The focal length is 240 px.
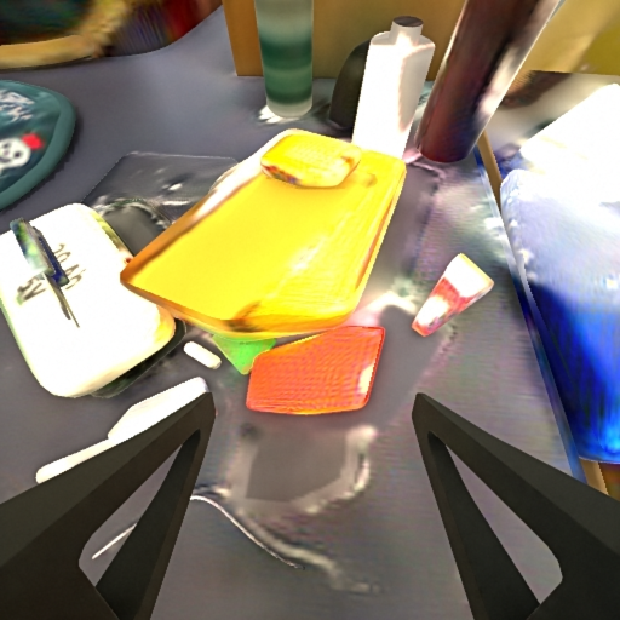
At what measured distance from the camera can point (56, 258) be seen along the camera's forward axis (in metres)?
0.171

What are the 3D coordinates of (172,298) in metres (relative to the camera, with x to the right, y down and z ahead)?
(-0.082, -0.007, 0.145)

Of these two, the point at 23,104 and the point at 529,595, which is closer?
the point at 529,595

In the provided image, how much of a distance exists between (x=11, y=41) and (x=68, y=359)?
1.753 ft

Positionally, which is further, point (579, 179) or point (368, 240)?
point (579, 179)

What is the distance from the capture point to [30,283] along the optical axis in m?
0.165

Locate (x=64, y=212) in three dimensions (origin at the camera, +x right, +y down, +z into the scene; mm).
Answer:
(-195, -77, 194)

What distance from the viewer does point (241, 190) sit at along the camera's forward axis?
0.611 feet

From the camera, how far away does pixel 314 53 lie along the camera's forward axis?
1.043 ft

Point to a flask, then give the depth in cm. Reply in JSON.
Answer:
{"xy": [463, 76], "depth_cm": 20.1}

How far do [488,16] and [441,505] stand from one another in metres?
0.299

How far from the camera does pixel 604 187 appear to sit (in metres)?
0.285

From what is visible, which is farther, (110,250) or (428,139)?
(428,139)

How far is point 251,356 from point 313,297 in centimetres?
6.0

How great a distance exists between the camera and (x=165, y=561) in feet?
0.252

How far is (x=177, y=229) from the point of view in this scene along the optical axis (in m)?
0.169

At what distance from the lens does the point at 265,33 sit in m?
0.235

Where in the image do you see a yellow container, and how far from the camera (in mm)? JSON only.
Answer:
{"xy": [231, 276], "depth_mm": 152}

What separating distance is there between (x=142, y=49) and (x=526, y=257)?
0.586 meters
